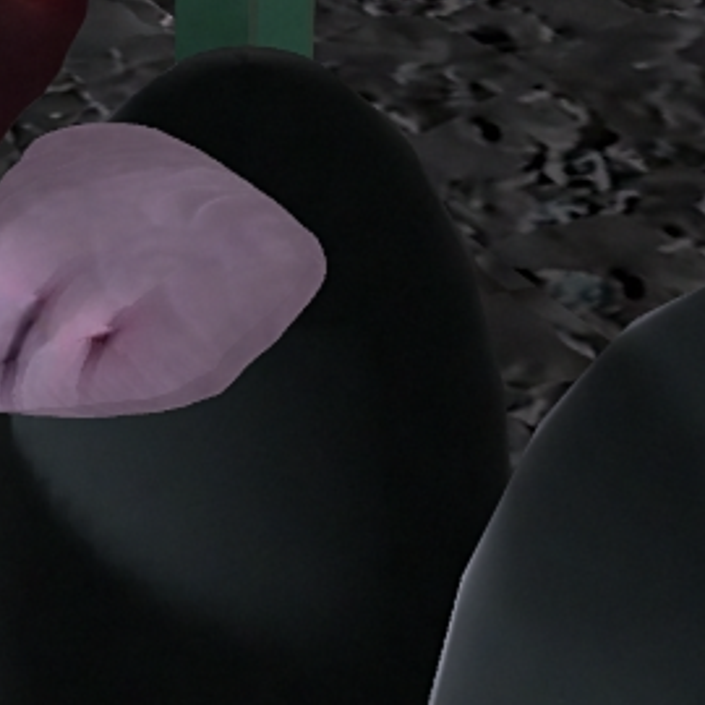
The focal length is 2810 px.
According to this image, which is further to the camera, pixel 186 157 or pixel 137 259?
pixel 186 157

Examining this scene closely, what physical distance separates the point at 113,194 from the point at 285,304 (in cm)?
8.5

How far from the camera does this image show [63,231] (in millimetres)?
957

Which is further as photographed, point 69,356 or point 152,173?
point 152,173

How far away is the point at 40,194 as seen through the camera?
977 mm

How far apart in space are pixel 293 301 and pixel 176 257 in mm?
43

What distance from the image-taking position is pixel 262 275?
93.1cm

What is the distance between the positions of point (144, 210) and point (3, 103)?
6.5cm

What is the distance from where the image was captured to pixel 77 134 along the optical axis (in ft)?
3.382

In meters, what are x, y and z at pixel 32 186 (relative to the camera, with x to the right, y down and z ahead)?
(-0.113, -0.059, 0.990)

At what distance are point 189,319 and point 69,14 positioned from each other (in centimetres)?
14.4

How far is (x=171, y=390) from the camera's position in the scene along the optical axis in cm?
91.5

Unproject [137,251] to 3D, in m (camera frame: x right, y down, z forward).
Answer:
(-0.073, -0.034, 0.945)

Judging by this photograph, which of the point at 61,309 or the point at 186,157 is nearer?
the point at 61,309

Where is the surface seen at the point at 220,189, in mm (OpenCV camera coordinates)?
(-46, -57, 974)

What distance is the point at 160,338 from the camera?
91.7 centimetres

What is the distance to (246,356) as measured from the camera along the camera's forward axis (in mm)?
923

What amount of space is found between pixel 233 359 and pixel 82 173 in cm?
11.0

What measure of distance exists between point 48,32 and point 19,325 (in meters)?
0.118

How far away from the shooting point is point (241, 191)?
976mm

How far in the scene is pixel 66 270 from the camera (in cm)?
94.4
